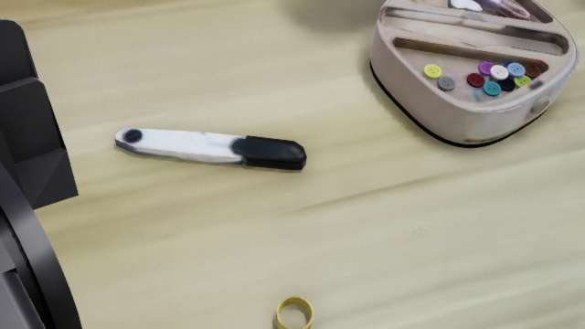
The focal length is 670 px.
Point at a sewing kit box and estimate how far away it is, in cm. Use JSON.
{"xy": [459, 48], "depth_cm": 42.5}
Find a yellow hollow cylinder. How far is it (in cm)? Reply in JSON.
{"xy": [282, 303], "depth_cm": 35.0}
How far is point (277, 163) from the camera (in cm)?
40.0
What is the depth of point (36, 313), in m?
0.111
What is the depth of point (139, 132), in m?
0.403
